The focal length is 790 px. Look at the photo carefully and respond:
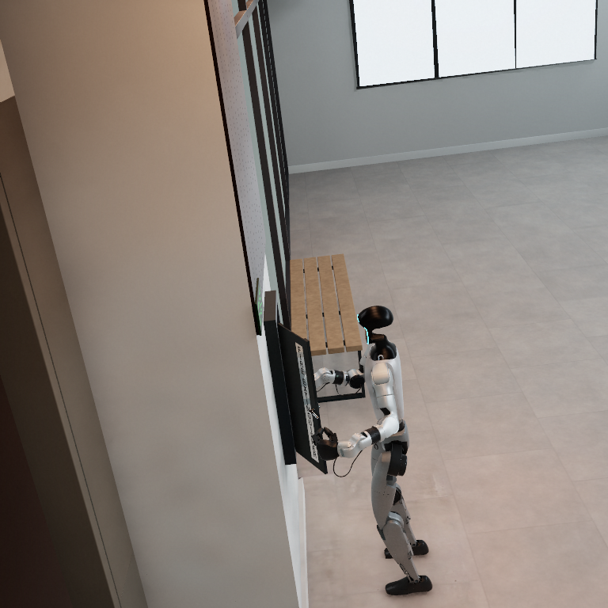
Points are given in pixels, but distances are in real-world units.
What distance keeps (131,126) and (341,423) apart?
2.79m

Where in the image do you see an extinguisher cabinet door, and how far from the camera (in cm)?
(292,348), 304.3 cm

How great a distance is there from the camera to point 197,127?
7.854 ft

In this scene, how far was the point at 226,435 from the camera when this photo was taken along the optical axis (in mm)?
2839

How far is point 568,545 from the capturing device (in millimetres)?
3611

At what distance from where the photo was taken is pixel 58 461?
2.48 metres

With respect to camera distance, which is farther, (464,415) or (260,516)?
(464,415)

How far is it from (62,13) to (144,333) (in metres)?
1.03

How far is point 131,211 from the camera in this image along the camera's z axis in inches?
98.25

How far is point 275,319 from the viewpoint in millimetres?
3055

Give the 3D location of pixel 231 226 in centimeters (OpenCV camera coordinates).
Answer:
(-23.2, -25.0, 252.2)

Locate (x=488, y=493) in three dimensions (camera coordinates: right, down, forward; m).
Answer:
(0.937, 0.966, 4.007)

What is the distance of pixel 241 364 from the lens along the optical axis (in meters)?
2.73

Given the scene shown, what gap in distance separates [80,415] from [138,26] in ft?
4.07

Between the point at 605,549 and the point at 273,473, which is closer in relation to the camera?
the point at 273,473

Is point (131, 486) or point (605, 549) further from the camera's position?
point (605, 549)

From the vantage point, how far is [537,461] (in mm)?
4202

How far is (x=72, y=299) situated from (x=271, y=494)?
40.56 inches
